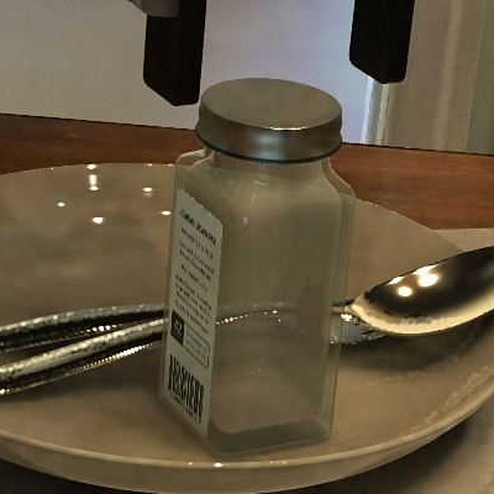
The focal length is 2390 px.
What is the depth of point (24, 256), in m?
0.832
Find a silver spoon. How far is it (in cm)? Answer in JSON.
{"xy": [466, 290], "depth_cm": 80.2}
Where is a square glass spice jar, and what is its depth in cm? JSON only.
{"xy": [264, 334], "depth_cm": 70.8}
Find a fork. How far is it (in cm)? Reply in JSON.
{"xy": [14, 341], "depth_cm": 76.9}
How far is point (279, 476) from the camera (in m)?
0.683
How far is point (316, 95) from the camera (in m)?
0.711
